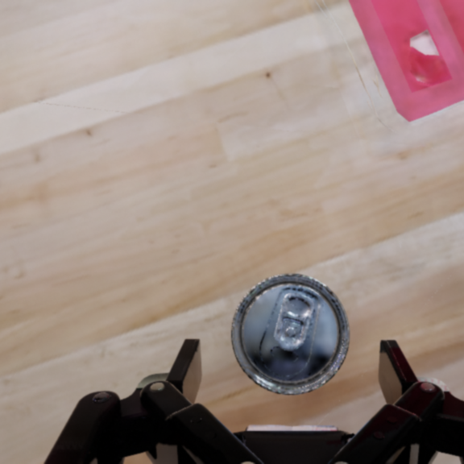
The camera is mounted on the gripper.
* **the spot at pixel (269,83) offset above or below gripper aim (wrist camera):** Up by 14 centimeters
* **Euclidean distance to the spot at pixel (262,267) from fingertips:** 11 centimeters
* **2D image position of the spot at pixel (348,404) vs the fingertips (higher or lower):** Lower
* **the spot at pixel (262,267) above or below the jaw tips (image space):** Above
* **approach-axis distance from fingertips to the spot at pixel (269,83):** 17 centimeters
